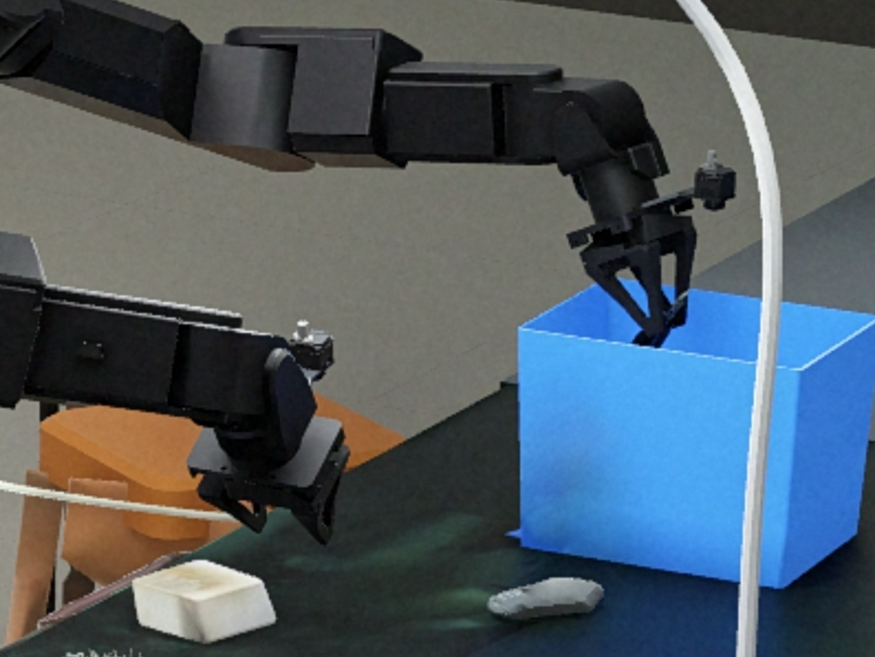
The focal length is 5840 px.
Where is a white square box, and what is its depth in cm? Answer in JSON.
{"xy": [203, 611], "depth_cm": 451.4}
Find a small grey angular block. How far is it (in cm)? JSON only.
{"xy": [569, 594], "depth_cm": 461.7}
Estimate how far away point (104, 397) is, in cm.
407.4
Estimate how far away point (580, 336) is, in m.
4.859
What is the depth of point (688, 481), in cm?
471.4
